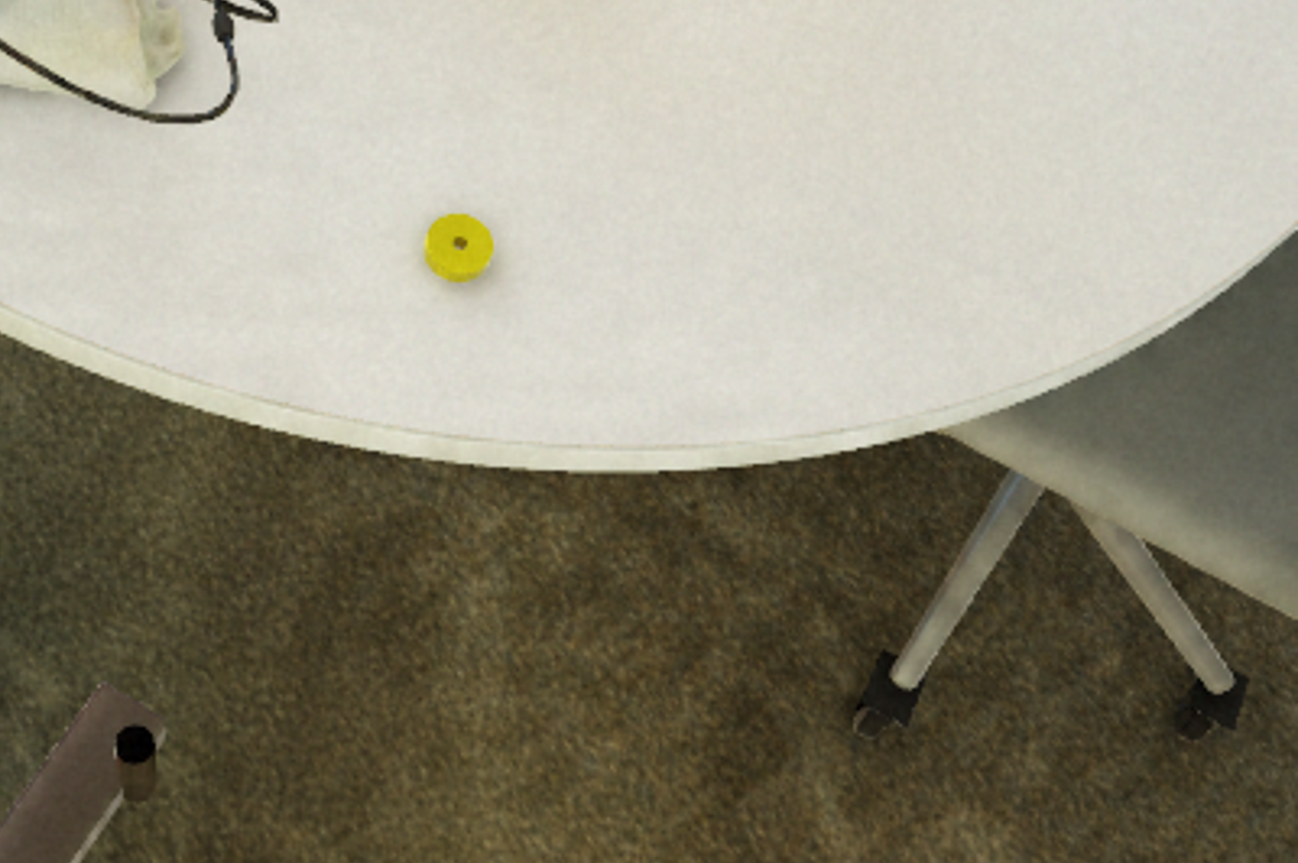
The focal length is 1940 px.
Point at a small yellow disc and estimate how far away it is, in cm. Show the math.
Pixel: (449, 264)
Opposite edges: (421, 248), (492, 248)
Size in the image = 492 - 421 = 71 px
Physical size ≈ 3.7 cm
Distance from the camera = focal length * physical size / size in the image = 1940 * 3.7 / 71 = 101.1 cm
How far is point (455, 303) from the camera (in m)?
1.017
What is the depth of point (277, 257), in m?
1.010
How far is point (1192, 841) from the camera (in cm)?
172.4
